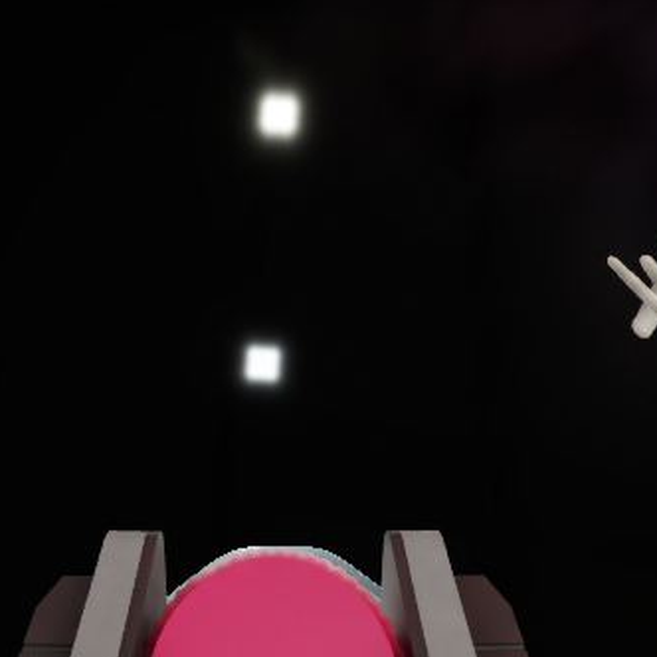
Query: Let me check the distance from pixel (x=246, y=606) to pixel (x=66, y=656). In cm, please.
Result: 2.1 centimeters
Query: In this picture, how far from the camera is pixel (x=66, y=656) in cm?
Result: 9.8 centimeters
Query: I want to know how far pixel (x=390, y=608) is from the camera. In cm, please.
Result: 11.1 centimeters
